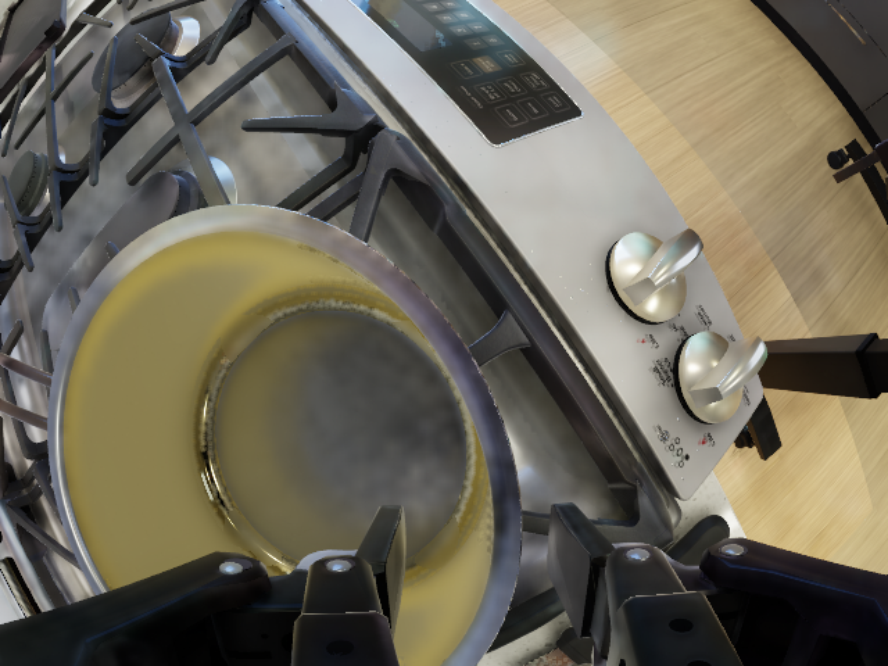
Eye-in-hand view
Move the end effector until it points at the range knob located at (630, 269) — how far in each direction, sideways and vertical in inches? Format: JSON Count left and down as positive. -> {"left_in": -3.5, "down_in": -3.8}
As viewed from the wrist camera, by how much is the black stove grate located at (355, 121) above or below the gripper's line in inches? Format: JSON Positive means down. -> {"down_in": -7.2}
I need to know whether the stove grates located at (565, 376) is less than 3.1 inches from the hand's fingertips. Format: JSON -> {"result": false}
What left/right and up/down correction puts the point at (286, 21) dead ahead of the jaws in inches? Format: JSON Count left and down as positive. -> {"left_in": 4.8, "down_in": -11.5}
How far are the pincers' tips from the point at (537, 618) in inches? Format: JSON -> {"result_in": 5.0}
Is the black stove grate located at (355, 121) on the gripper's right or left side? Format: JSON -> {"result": "left"}
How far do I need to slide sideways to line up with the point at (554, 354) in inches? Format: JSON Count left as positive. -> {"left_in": -1.7}
